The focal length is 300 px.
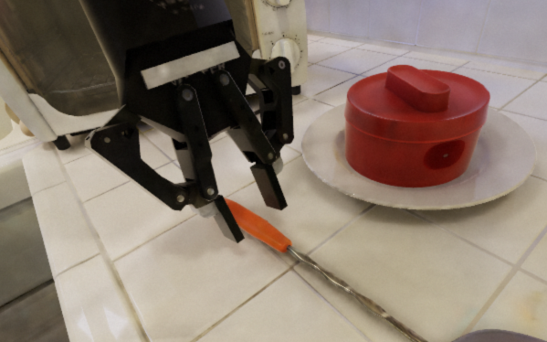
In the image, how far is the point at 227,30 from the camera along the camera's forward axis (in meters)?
0.200

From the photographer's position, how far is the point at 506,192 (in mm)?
210

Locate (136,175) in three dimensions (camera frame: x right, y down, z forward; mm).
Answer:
(-72, 5, 171)

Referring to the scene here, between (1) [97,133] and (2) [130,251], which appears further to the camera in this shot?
(2) [130,251]

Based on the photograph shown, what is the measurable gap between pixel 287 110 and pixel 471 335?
18.3 cm

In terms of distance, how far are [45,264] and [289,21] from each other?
0.542m

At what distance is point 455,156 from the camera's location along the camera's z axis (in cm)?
23.8

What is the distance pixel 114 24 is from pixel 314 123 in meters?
0.225

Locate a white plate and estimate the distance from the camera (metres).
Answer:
(503, 164), 0.246 metres

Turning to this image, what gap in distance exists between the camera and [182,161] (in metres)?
0.204

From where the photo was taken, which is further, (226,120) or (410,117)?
(410,117)

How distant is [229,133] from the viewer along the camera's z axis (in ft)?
0.742

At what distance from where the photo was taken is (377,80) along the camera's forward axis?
31.2cm

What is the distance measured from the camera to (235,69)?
0.206 meters

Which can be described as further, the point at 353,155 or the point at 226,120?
the point at 353,155

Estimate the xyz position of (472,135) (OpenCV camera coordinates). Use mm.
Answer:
(161, -26, 235)

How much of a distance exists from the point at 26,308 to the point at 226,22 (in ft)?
1.957

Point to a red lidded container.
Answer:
[441, 121]

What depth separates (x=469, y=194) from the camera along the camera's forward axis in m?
0.219
